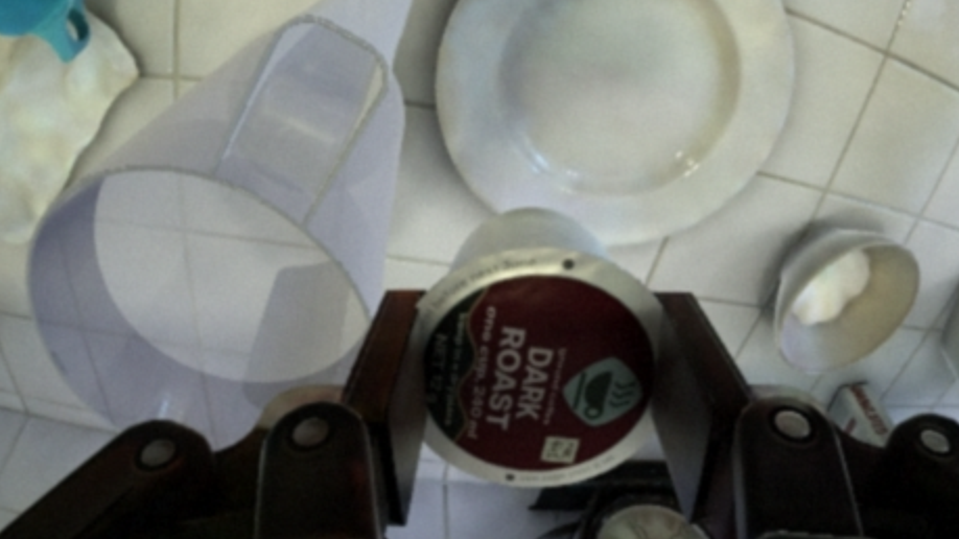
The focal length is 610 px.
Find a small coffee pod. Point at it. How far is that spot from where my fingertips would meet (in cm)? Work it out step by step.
Where the fingertips would meet: at (538, 335), depth ≈ 11.2 cm
Small coffee pod: at (552, 329), depth ≈ 9.9 cm
Ahead = object depth − fingertip depth = 9.9 − 11.2 = -1.3 cm
Right of the fingertips ≈ 0.2 cm
Down from the fingertips ≈ -0.2 cm
Straight-line distance = √(ahead² + right² + down²) = √((-1.3)² + 0.2² + (-0.2)²) = 1.3 cm
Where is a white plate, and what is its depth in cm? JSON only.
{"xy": [602, 65], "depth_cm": 32.8}
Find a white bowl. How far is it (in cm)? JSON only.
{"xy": [815, 308], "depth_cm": 44.0}
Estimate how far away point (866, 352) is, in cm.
42.6
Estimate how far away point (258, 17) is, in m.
0.30
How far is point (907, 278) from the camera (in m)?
0.40
